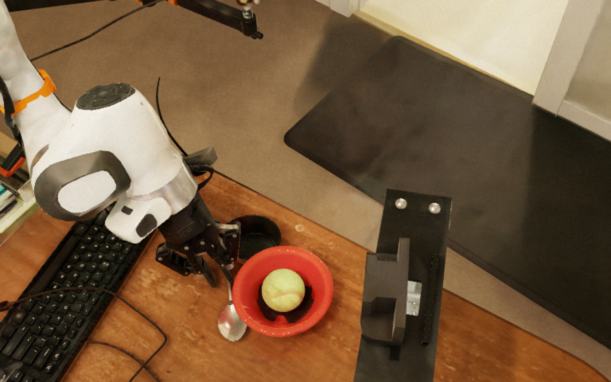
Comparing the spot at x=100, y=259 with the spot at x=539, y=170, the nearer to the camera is the spot at x=100, y=259.
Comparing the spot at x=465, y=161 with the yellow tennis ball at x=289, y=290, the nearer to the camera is the yellow tennis ball at x=289, y=290.
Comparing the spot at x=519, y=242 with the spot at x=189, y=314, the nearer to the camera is the spot at x=189, y=314.
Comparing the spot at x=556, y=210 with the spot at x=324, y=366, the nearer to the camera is the spot at x=324, y=366.
